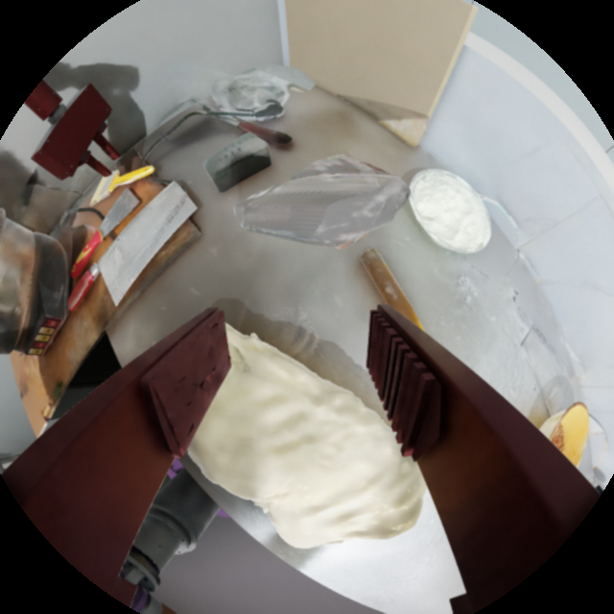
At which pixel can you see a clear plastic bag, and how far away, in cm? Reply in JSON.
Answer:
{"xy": [321, 203], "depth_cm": 22.0}

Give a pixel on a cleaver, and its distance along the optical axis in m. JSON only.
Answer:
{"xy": [174, 200], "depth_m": 0.334}

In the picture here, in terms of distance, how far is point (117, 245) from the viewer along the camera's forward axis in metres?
0.326

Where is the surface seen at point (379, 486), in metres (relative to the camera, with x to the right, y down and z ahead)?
(0.075, 0.185, 0.192)

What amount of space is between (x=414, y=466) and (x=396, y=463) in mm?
31

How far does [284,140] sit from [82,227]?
0.483 m

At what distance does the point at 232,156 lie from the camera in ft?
1.048

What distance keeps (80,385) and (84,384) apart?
16 millimetres

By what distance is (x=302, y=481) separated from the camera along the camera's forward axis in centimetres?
17.6

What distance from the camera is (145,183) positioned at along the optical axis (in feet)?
1.184

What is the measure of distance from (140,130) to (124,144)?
0.174 feet

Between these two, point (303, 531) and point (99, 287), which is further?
point (99, 287)

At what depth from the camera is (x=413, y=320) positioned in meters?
0.291

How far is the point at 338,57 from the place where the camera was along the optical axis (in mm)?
301

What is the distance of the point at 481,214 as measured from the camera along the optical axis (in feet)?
1.023

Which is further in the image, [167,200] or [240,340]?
[167,200]

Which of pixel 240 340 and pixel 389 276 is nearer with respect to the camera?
pixel 240 340

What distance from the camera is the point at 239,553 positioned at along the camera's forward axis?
88.5 centimetres

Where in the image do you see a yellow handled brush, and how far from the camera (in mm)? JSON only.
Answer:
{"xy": [119, 180], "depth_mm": 349}

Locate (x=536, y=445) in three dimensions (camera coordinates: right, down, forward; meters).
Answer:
(0.027, 0.016, 0.015)
